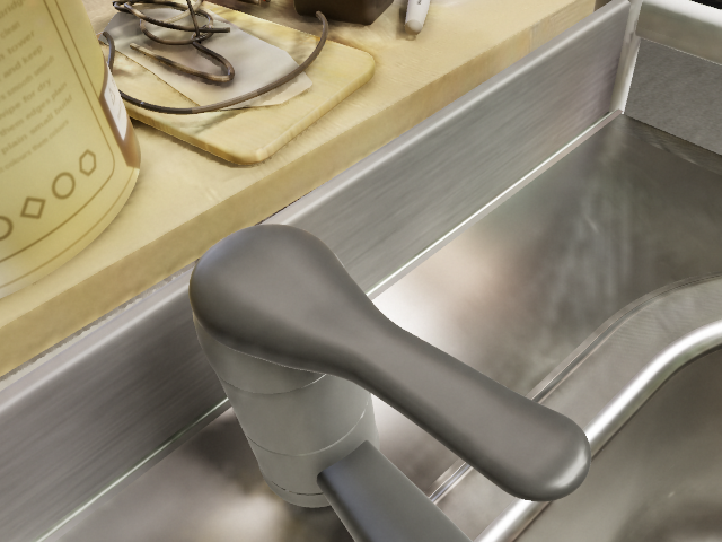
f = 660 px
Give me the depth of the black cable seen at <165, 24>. 421 mm
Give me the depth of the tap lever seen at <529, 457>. 115 mm
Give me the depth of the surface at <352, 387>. 194 mm
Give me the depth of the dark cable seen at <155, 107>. 365 mm
